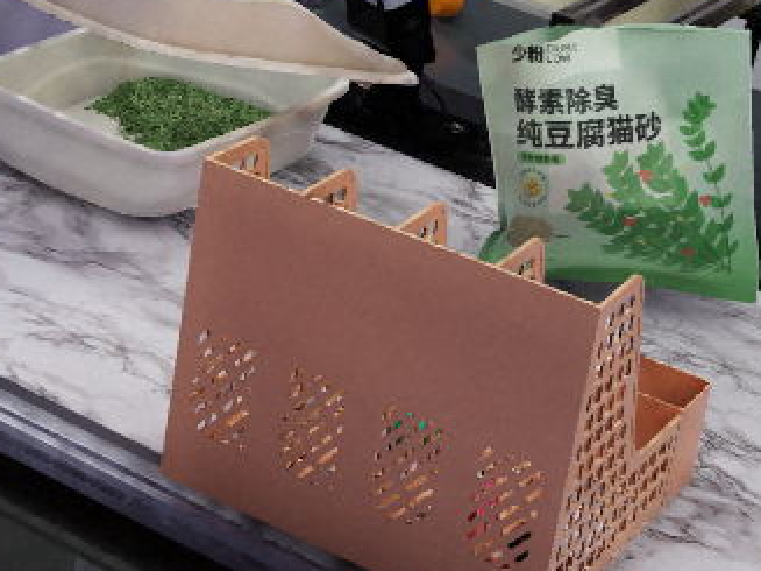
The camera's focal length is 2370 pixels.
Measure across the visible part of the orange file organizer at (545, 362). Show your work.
True span ≈ 43.8 cm
Edge pixels: (184, 307), (679, 489)
Apparent span = √((679 - 184)² + (489 - 307)²) = 527 px
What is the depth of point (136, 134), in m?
2.50
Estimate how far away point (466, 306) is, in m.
1.69
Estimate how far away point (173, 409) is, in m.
1.85
